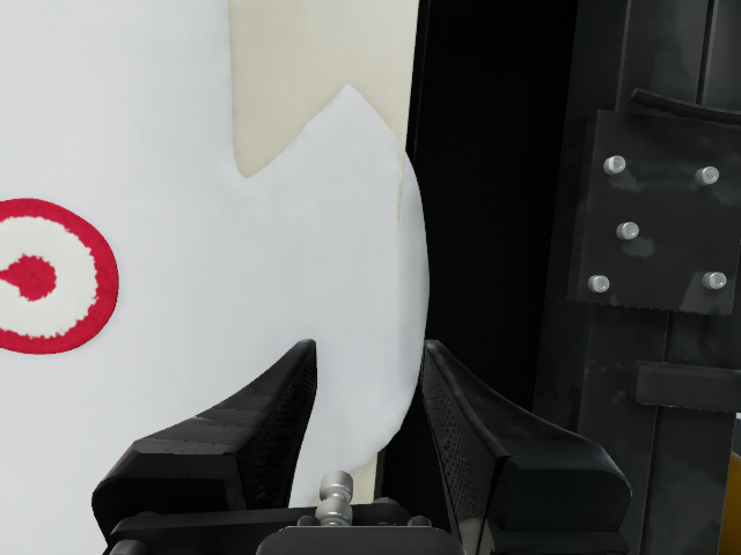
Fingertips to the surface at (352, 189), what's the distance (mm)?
88 mm.
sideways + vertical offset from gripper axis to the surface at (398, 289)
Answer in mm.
16 mm to the right, then 13 mm up.
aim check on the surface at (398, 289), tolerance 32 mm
Yes.
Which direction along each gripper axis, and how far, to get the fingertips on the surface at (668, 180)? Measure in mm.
147 mm to the right, then 69 mm up, then 51 mm forward.
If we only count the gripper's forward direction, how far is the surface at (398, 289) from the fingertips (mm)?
46 mm.
